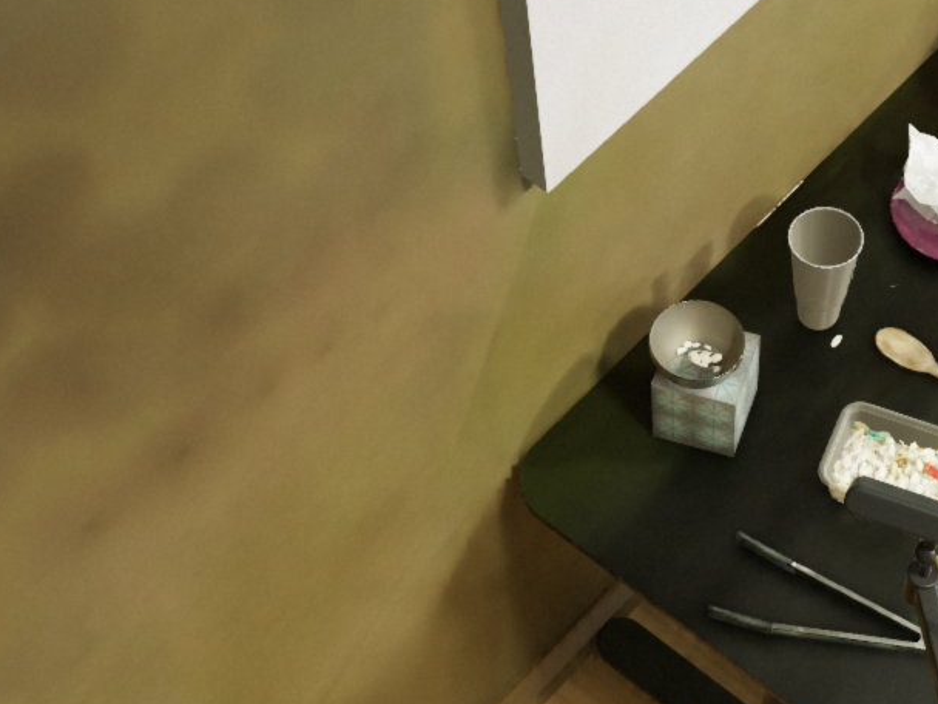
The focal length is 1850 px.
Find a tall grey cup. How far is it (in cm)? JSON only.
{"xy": [833, 261], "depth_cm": 252.0}
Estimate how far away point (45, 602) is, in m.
1.793
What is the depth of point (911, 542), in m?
2.405
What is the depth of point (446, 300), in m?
2.067
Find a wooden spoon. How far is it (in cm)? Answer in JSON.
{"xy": [917, 352], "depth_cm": 253.5}
